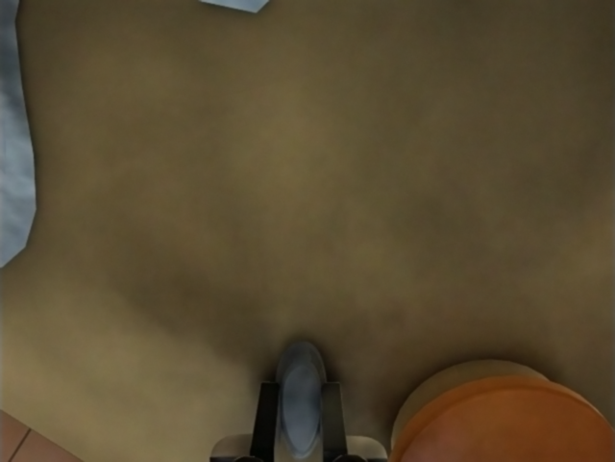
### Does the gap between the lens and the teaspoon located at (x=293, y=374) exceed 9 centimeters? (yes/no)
Yes.

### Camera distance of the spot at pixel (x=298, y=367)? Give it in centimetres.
Looks like 16.5 centimeters.

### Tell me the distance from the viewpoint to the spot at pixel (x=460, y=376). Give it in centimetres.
The depth is 16.3 centimeters.

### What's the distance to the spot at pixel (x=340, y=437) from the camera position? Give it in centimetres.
Close to 14.2 centimeters.

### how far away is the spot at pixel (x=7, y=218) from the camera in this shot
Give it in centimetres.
15.7 centimeters, roughly.

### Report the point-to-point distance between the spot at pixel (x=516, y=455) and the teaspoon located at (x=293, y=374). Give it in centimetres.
They're about 7.6 centimeters apart.

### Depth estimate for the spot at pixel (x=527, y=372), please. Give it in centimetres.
It's roughly 16.4 centimeters from the lens.

